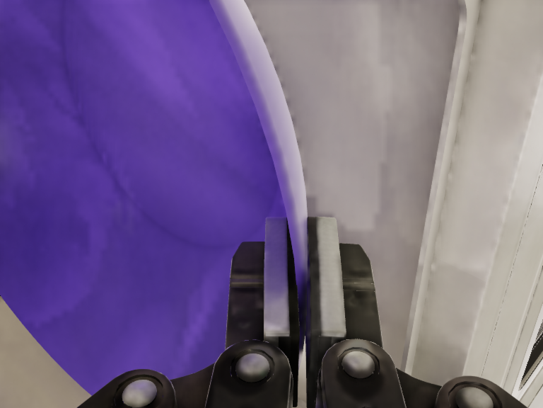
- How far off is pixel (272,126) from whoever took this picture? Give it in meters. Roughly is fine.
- 0.10 m
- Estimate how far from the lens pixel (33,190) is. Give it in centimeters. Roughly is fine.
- 25 cm
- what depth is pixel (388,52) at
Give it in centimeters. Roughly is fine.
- 16 cm
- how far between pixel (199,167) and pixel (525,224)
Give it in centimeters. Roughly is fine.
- 11 cm
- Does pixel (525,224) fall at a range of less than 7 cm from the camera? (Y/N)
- N
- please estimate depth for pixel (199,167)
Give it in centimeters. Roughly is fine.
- 20 cm
